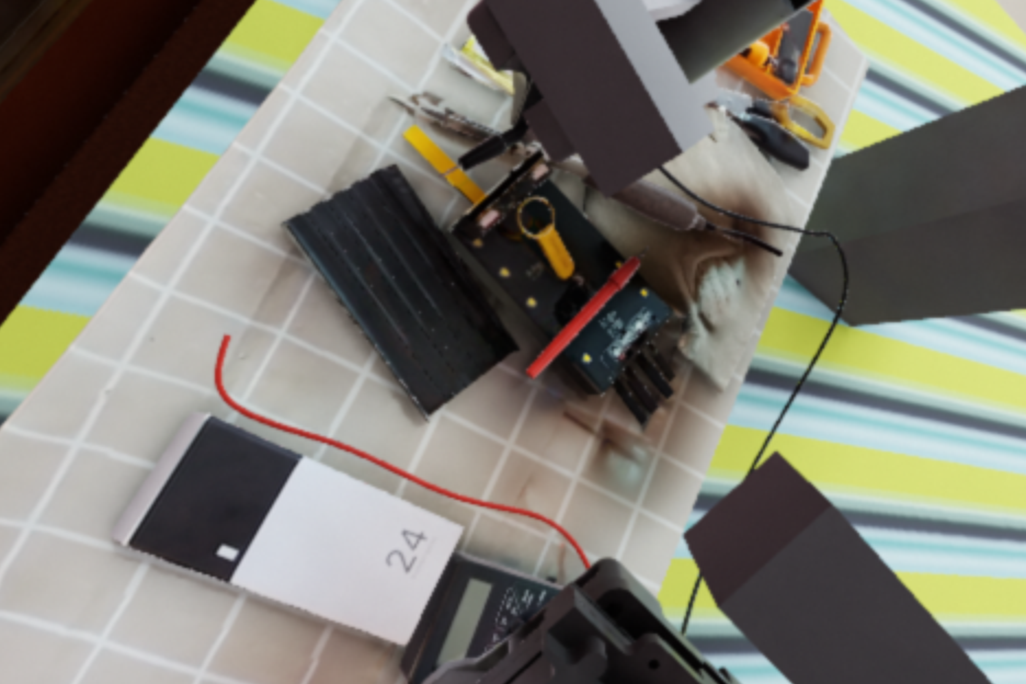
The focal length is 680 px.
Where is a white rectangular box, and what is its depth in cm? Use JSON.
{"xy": [351, 577], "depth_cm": 32.3}
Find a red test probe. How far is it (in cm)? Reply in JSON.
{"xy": [538, 367], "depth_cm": 37.8}
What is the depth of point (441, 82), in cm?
39.5
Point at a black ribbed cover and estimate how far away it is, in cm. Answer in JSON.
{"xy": [452, 340], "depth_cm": 38.1}
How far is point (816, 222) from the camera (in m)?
0.744
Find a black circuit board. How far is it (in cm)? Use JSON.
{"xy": [540, 261], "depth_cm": 39.2}
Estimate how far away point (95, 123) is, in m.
0.659
